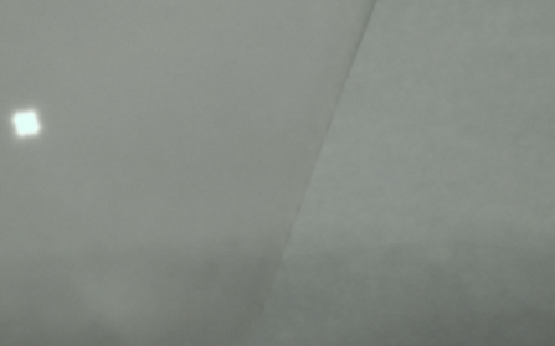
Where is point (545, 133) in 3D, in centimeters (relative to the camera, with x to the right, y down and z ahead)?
(4.4, -0.6, 14.2)

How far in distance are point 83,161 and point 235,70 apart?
0.103 ft

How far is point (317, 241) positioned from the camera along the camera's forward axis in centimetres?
15.5

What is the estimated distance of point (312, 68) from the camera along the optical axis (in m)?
0.137

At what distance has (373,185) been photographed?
0.148m

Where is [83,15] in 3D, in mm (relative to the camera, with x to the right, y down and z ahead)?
(-29, -23, 131)

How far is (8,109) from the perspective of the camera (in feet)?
0.463

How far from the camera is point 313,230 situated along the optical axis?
6.05 inches

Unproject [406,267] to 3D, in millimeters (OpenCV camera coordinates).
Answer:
(24, 17, 159)

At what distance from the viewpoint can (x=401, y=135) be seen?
142 mm

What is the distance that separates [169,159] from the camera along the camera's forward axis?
14.7 centimetres

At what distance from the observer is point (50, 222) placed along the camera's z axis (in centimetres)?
15.5

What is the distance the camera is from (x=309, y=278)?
0.527ft
